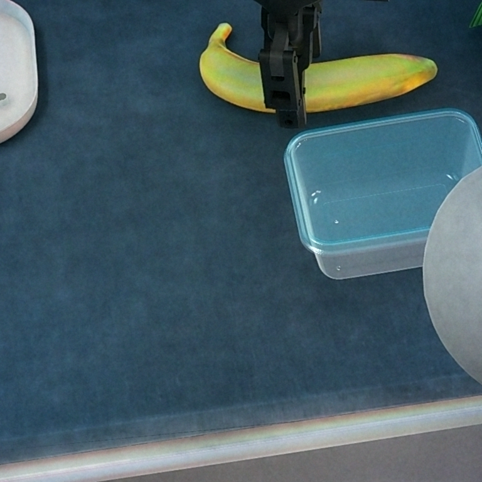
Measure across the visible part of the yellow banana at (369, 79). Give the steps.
Actual span ≈ 3.6 cm
Edge pixels: (366, 55), (373, 102)
Apparent span = √((373 - 366)² + (102 - 55)²) = 48 px
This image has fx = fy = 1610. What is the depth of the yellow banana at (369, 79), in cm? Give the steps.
Distance from the camera = focal length · actual span / apparent span = 1610 · 3.6 / 48 = 120.8 cm
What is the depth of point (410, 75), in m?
1.23
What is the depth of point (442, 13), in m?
1.30
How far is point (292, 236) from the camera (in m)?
1.18
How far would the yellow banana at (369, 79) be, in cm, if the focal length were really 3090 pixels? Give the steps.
Distance from the camera = focal length · actual span / apparent span = 3090 · 3.6 / 48 = 231.8 cm
